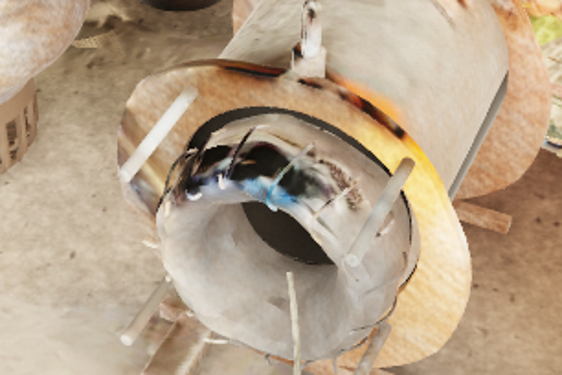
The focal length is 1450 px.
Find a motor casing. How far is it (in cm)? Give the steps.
Position in the image: (291, 153)
Endpoints: (145, 78), (459, 221)
Apparent size = sqrt((459 - 145)**2 + (221 - 78)**2) = 345 px
Actual size ~ 25.2 cm
Distance = focal length * actual size / apparent size = 1450 * 25.2 / 345 = 105.9 cm
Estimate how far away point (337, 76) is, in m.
1.05
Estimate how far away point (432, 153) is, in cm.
106.7
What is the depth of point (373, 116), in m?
1.01
